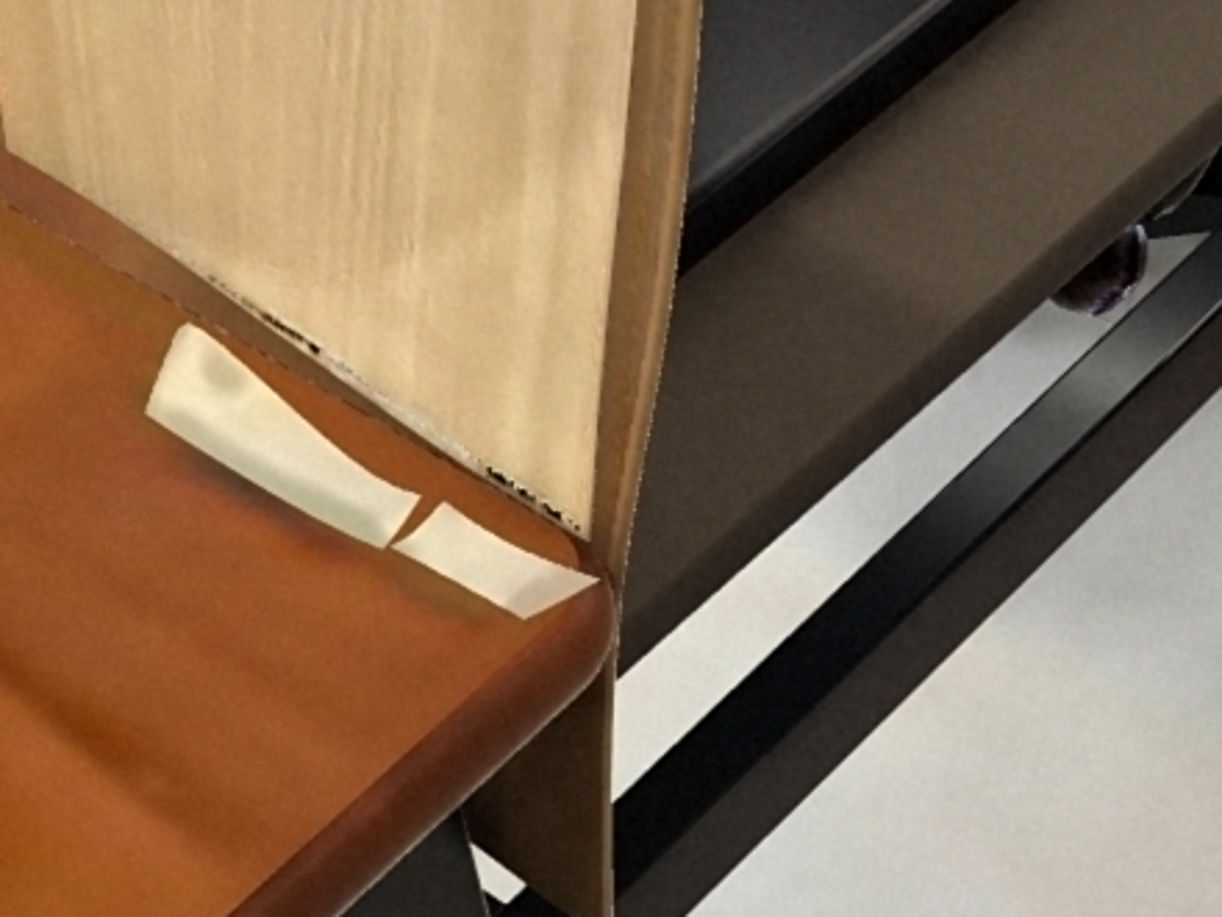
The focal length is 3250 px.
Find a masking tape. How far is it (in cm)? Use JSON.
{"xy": [212, 384], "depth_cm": 70.3}
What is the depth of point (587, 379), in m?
0.637
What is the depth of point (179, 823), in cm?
62.1
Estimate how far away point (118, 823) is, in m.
0.624
